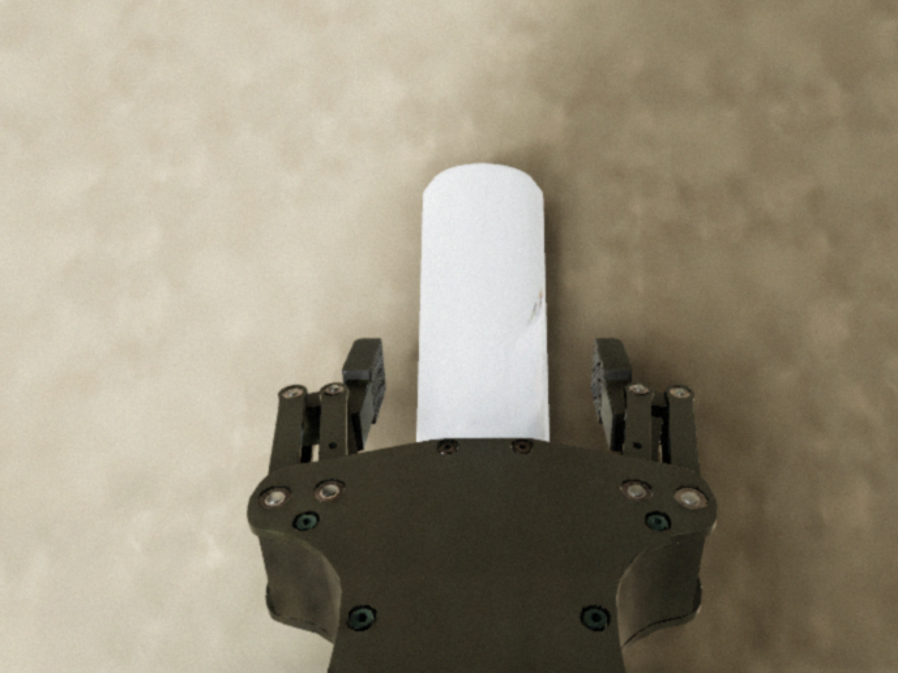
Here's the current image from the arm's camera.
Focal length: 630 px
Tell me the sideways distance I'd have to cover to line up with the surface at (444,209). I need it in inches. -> Close to 0.5in to the left.
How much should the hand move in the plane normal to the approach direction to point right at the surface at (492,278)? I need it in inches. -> Go 0.1in to the right and 1.1in up.
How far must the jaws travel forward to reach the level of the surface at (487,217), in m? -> 0.017m or so.
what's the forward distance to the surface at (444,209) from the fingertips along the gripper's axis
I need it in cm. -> 2.2cm or so.
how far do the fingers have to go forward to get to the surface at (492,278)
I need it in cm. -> It's 0.5cm.
